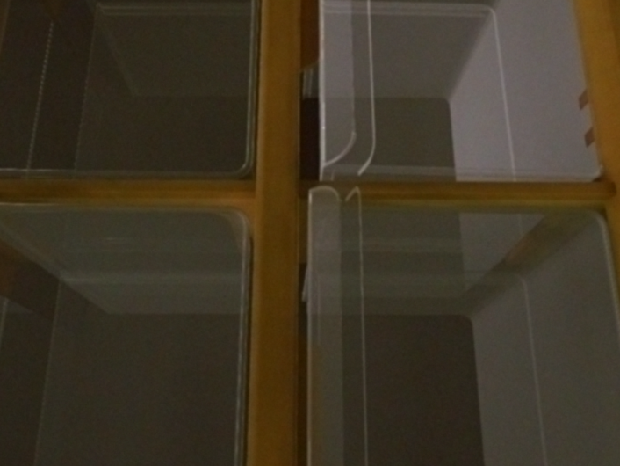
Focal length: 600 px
From the camera's point of view, is the spot at pixel x=308, y=191 more than 0.23 m away? (yes/no)
=> No.
How far does the camera sit from the spot at pixel x=592, y=98?
=> About 0.174 m.
Work out how far the spot at pixel x=302, y=29 is from the camera's viewpoint.
=> About 0.180 m.
How far apart are the spot at pixel x=302, y=29 and the spot at pixel x=585, y=187 in real space, point to point?
=> About 0.092 m.
For this image, determine the depth of the spot at pixel x=261, y=396.
=> About 0.138 m.
Would the spot at pixel x=292, y=38 be more than 0.39 m from the camera in this shot? (yes/no)
=> No.
What's the z-distance of the spot at pixel x=591, y=52 from the camera?
=> About 0.176 m.
Please compute the straight-line distance between the spot at pixel x=591, y=52 and the spot at pixel x=292, y=38.
=> About 0.086 m.
